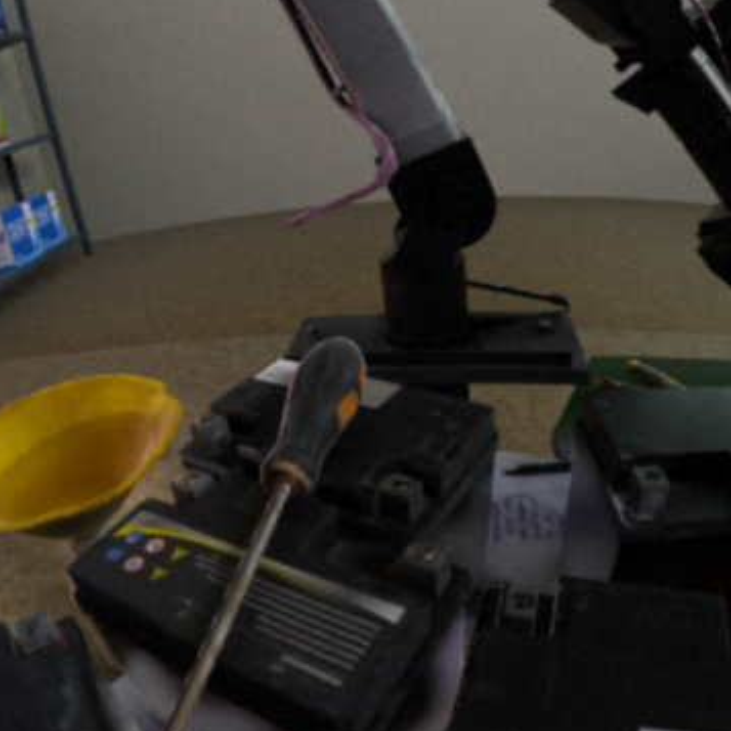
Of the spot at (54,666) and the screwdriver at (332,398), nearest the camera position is the spot at (54,666).
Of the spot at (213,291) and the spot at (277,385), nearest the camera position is the spot at (277,385).
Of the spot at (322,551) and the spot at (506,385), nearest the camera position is the spot at (322,551).
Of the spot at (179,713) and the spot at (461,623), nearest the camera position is the spot at (179,713).
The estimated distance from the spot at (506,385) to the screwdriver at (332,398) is 95.6 cm.
